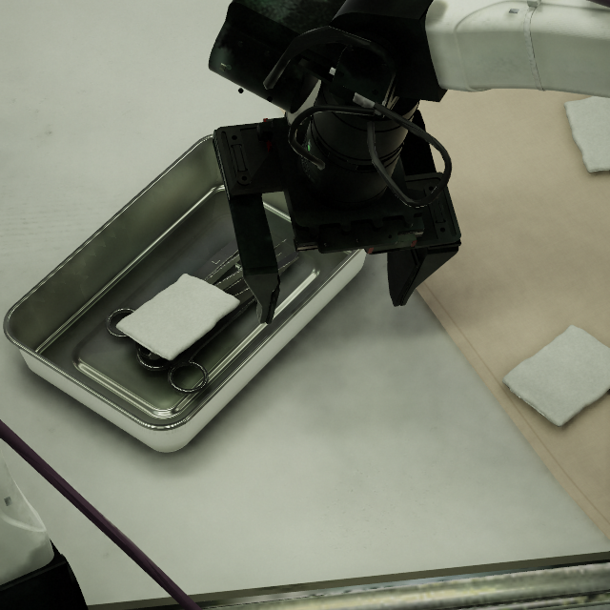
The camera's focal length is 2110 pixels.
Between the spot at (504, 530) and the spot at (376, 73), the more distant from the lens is the spot at (504, 530).
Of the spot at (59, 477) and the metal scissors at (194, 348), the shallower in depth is the spot at (59, 477).
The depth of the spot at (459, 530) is 1.34 metres.
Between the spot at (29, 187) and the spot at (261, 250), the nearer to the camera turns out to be the spot at (261, 250).
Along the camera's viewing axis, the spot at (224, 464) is 1.38 metres out.
